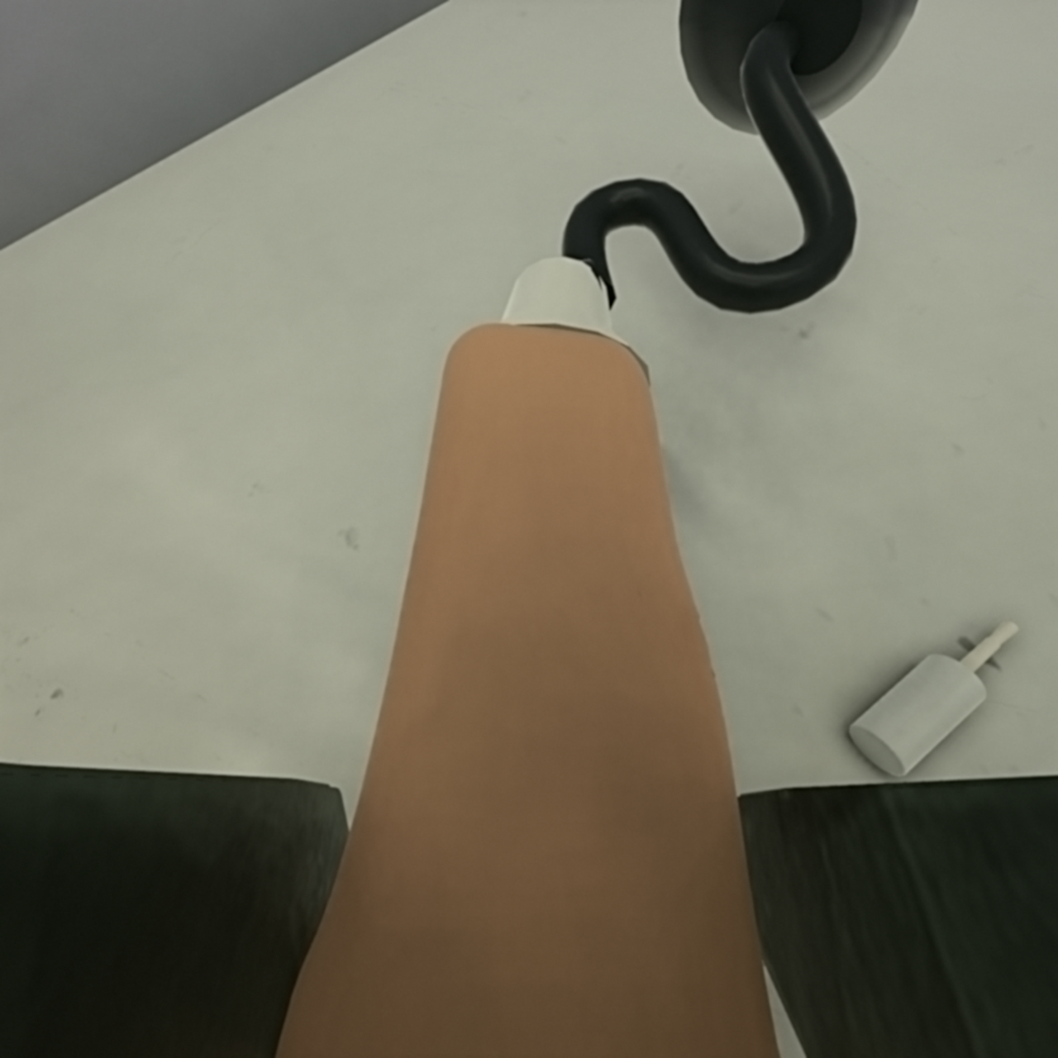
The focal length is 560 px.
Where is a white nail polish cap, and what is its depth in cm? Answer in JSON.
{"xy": [950, 694], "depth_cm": 14.4}
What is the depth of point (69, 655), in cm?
17.7
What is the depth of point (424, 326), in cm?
22.7
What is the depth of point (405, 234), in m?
0.250
